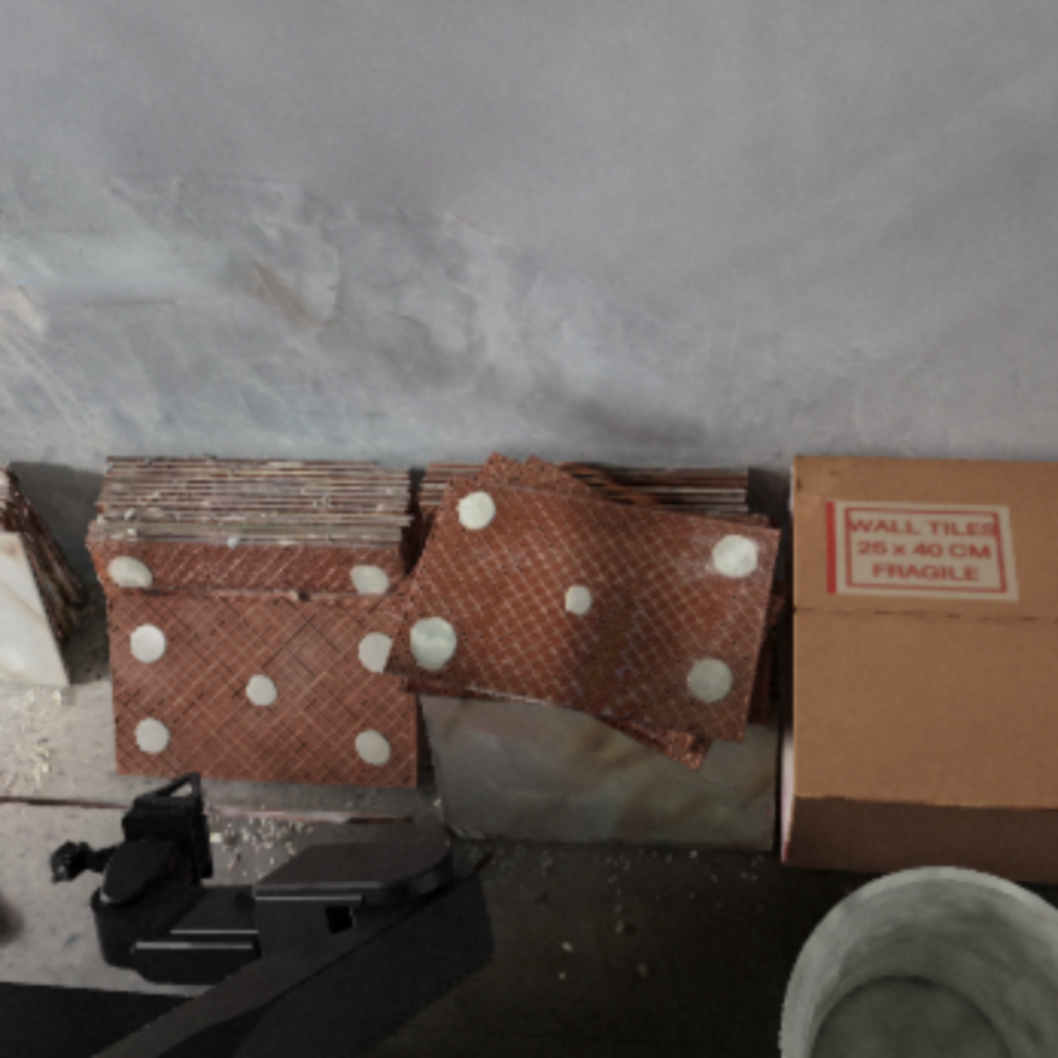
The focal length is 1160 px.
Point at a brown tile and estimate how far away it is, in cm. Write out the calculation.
Pixel: (311, 709)
Endpoints: (259, 781), (266, 590)
Span in the image = √((266 − 259)² + (781 − 590)²) = 191 px
Actual span ≈ 24.9 cm
Depth = focal length × actual span / span in the image = 1160 × 24.9 / 191 = 151.2 cm
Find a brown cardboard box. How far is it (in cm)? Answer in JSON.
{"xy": [986, 673], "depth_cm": 120.1}
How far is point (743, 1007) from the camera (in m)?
1.294
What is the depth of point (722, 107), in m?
0.967
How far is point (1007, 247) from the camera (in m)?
1.081
